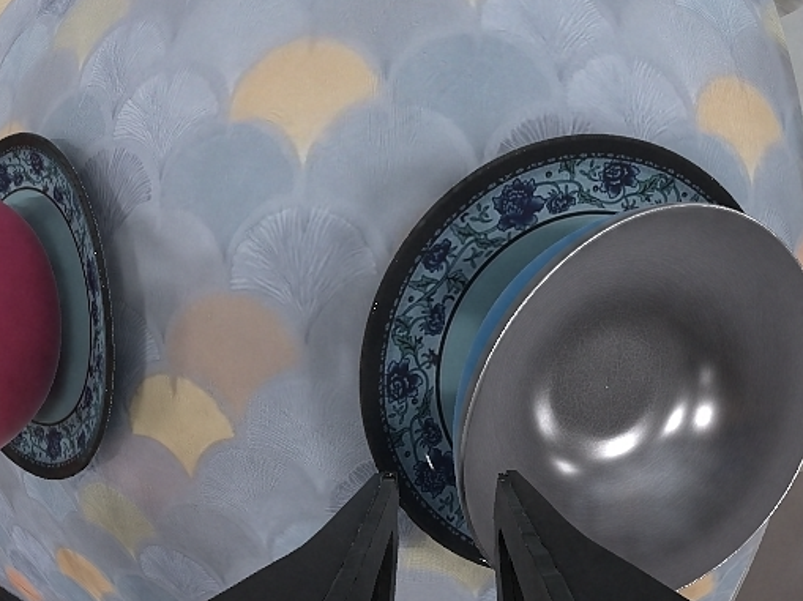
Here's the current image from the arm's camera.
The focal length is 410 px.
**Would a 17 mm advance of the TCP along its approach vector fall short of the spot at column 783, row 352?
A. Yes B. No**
A

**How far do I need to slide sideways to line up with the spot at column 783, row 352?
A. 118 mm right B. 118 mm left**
A

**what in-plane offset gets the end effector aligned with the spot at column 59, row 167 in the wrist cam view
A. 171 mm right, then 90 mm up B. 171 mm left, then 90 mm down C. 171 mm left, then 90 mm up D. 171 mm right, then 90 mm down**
C

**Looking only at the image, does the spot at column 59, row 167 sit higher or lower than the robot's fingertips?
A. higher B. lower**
A

